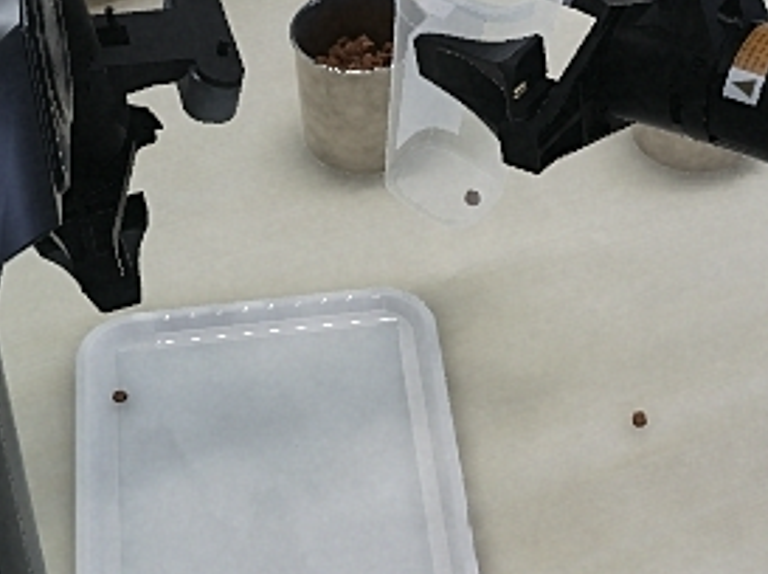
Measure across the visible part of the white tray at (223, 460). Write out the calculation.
Real span ≈ 19.4 cm
Edge pixels: (76, 525), (461, 477)
Apparent span = sqrt((461 - 76)^2 + (525 - 477)^2) = 388 px
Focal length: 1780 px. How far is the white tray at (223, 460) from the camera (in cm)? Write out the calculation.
Distance = focal length * real span / apparent span = 1780 * 19.4 / 388 = 89.0 cm
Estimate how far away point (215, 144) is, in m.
1.083
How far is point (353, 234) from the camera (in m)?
1.034
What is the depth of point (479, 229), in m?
1.036
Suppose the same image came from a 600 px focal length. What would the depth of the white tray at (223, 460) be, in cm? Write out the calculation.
Distance = focal length * real span / apparent span = 600 * 19.4 / 388 = 30.0 cm
